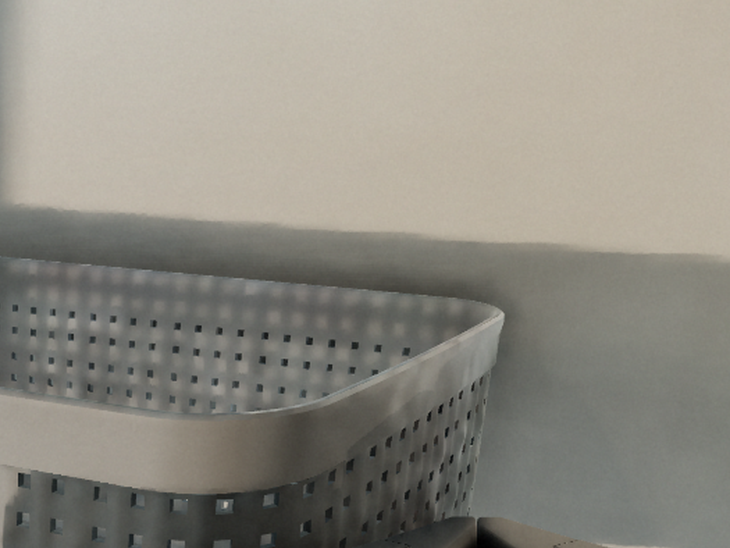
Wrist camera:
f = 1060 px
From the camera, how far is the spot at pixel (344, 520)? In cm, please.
14.3 centimeters
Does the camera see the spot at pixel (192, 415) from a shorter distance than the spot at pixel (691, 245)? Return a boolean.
true
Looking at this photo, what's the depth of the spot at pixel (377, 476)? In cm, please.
15.0 centimeters
